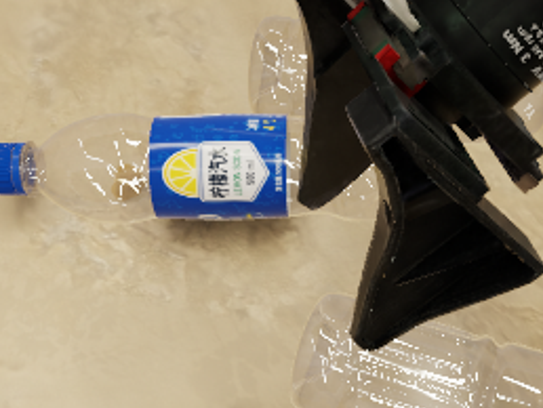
**How far does the surface at <240, 337> lie from the point of view of this shot (centimetres)? Roughly is fine. Number only.**
54

**Could you work out the distance between the surface at <245, 287> and the surface at <144, 223> (centimetres)? Roughly is fine. Number only.**
8

**Tell me how far into the scene the surface at <455, 158> sits, measured from the camera. Measure in centimetres. Roughly is fine. Number only.**
31

